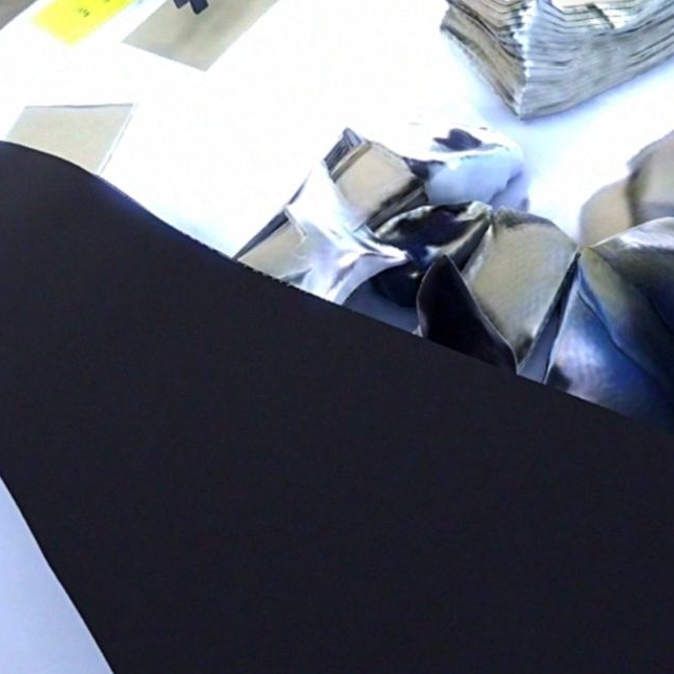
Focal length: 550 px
Q: How far does the surface at [559, 153] lie from the point of view of this shot? No need to be exact.
A: Roughly 20 in from the viewpoint.
Q: Find the distance between the surface at [457, 205] and the camera. No need to be exact.
A: Roughly 18 in from the viewpoint.
Q: How much distance separates the camera from the surface at [506, 551]? No need to be exact.
A: Depth: 9 in.
Q: quick q: the surface at [402, 56] farther from cam than the surface at [513, 478]? Yes or no?
A: yes
Q: I'm trying to figure out if the surface at [8, 55] or the surface at [479, 154] is closer to the camera. Which?
A: The surface at [479, 154] is the nearer one.
Q: Distance of the surface at [506, 551] relative to the surface at [479, 154]? No need to be exact.
A: My estimate is 13 in.
